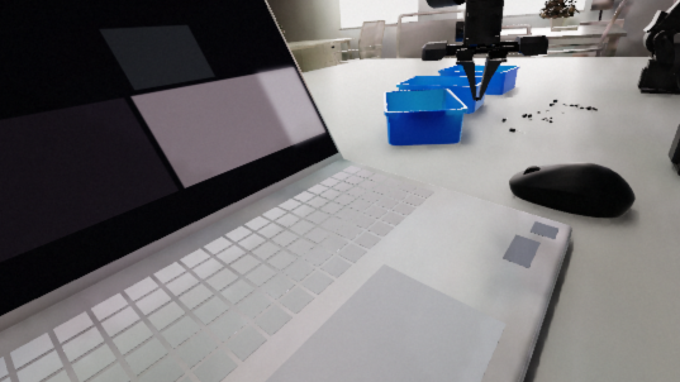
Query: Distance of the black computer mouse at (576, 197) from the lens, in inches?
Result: Depth: 11 inches.
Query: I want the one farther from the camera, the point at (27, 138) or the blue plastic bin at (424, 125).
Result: That would be the blue plastic bin at (424, 125).
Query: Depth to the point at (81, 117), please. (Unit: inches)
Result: Estimated at 9 inches.
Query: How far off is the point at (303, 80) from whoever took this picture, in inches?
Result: The camera is 15 inches from the point at (303, 80).
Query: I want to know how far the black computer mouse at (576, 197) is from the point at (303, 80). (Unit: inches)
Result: approx 12 inches
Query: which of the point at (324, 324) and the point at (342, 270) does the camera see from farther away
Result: The point at (342, 270) is farther.
